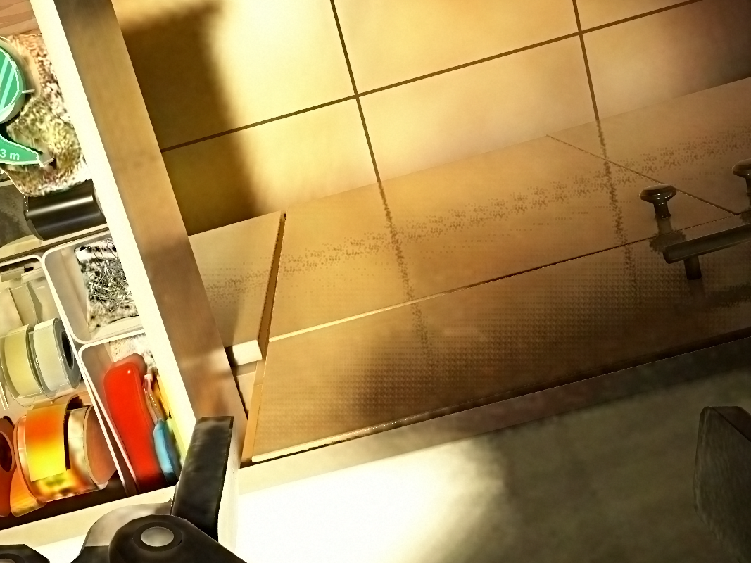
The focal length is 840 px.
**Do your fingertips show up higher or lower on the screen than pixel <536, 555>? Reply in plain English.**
The fingertips are higher in the picture.

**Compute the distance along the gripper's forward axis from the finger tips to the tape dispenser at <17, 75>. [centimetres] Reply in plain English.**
Along the gripper's pointing direction, the tape dispenser at <17, 75> lies ahead of the fingertips by 38.3 cm.

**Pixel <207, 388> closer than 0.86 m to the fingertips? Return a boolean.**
True

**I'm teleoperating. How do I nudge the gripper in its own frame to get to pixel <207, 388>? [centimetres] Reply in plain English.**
In gripper coordinates, the offset from the fingertips to pixel <207, 388> is 8.5 cm to the left, 15.0 cm down and 38.9 cm forward.

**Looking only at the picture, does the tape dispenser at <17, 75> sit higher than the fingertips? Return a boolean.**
True.

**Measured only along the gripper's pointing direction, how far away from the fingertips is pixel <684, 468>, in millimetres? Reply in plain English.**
The forward distance from the fingertips along the tool axis to pixel <684, 468> is 255 mm.

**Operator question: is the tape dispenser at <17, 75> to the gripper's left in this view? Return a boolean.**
True

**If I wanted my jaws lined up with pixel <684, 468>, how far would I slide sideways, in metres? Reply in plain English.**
Measured left/right from the fingertips, pixel <684, 468> sits 0.183 m to the right.

